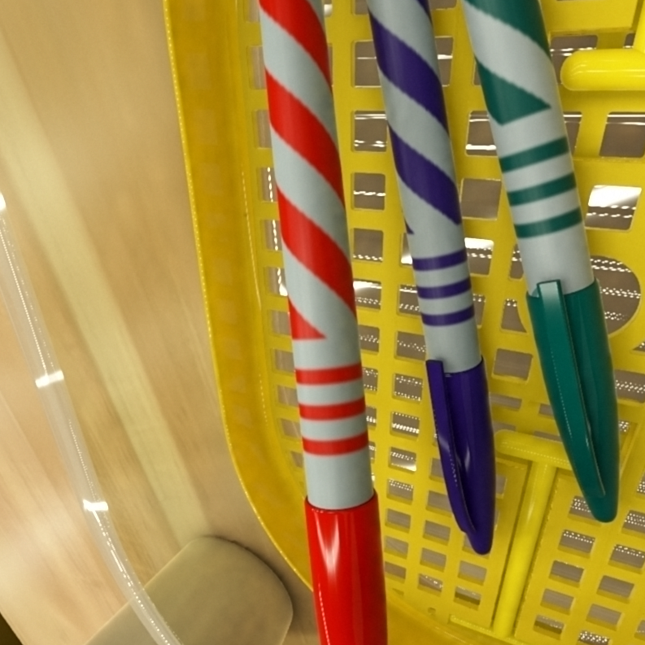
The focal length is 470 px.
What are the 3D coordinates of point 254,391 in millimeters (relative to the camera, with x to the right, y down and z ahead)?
(-18, 19, 126)

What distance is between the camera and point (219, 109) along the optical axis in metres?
0.097

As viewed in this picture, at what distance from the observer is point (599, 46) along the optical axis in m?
0.074

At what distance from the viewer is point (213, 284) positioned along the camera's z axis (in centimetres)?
10.4

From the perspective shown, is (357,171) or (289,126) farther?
(357,171)

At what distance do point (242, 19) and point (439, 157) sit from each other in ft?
0.155

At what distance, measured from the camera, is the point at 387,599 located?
139 millimetres

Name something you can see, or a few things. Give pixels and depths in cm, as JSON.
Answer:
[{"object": "green striped pen", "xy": [548, 164], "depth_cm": 6.9}, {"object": "purple striped pen", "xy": [403, 49], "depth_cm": 7.3}, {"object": "red striped pen", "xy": [307, 152], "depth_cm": 6.5}]

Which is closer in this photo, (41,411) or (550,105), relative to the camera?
(550,105)

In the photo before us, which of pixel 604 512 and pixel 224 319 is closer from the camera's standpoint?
pixel 604 512

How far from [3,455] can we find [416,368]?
0.255 meters

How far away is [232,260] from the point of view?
10.9 centimetres

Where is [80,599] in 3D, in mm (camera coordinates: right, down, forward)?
(-155, 179, 299)

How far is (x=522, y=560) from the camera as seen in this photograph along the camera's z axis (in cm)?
11.1

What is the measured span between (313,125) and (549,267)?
42 mm

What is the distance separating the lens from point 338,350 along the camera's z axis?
6.6cm

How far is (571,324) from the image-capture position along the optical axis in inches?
2.92

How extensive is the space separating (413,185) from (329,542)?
58 mm
